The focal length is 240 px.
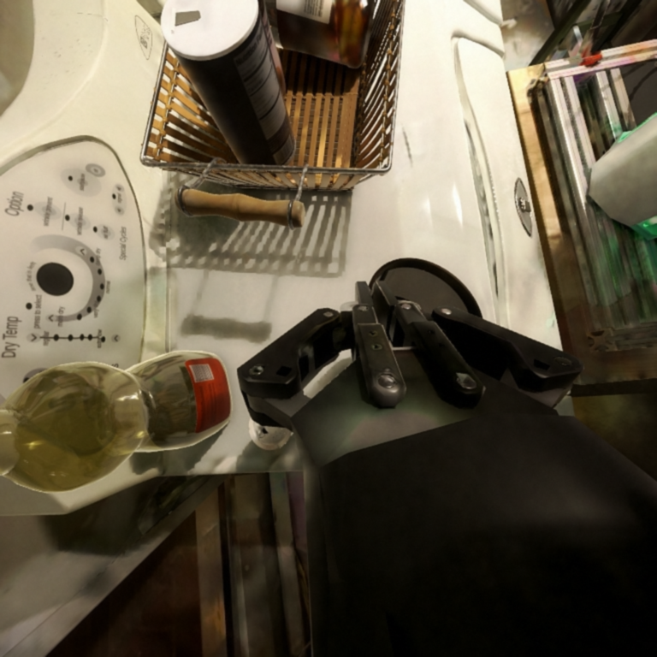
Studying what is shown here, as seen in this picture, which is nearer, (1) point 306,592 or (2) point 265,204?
(2) point 265,204

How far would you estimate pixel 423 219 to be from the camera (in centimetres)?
31.0

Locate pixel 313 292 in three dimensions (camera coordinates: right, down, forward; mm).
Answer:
(-20, -47, 314)

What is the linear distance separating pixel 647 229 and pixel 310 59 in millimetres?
565

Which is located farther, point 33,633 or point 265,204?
point 33,633

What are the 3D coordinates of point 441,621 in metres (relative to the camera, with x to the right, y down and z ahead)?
(0.014, 0.037, 0.030)

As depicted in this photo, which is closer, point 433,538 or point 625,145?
point 433,538

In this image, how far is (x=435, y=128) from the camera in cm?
32.2

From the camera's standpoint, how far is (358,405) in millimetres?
76

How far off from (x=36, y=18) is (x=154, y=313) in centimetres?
42.0

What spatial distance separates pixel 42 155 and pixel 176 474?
38.1 centimetres

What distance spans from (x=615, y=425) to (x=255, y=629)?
1733mm

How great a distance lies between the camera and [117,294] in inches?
11.13

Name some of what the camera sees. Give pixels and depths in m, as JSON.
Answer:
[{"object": "slatted basket", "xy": [328, 72], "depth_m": 0.339}, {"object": "bottle", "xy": [180, 392], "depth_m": 0.223}]

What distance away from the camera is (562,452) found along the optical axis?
38 mm

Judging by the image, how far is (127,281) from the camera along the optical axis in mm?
293

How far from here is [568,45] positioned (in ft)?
1.472

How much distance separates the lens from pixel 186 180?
35.3cm
